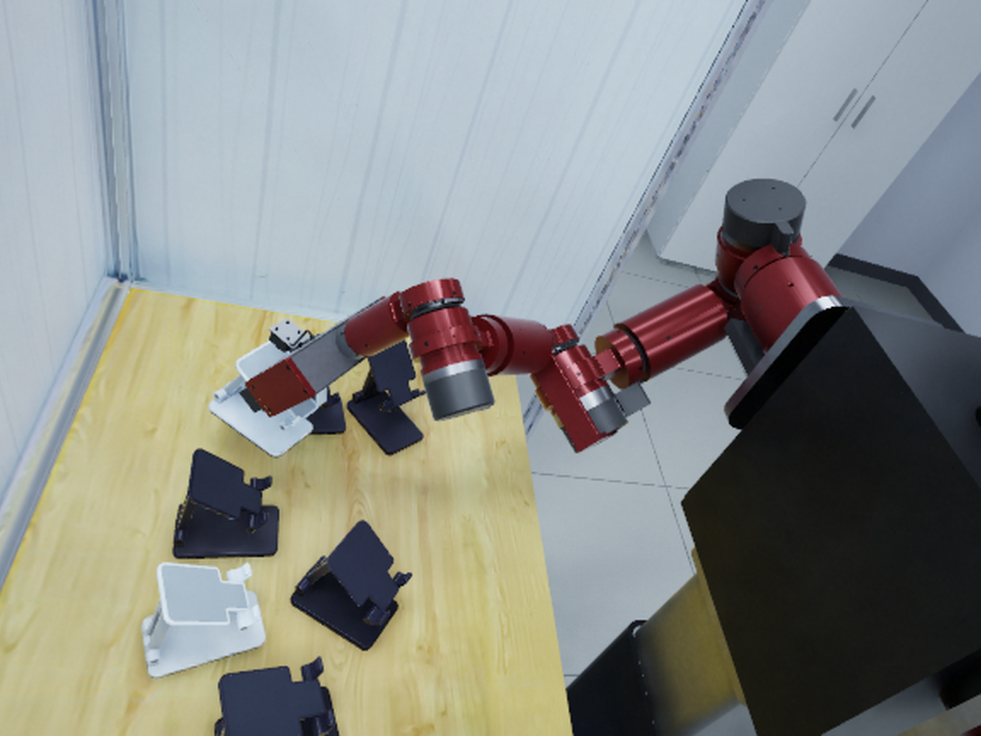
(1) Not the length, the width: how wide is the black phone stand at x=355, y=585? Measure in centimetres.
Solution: 11.1 centimeters
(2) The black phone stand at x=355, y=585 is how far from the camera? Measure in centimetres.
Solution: 71.7 centimeters
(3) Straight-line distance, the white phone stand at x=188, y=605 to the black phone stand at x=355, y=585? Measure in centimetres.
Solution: 15.7 centimeters
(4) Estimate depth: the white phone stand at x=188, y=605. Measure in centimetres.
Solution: 63.6 centimeters
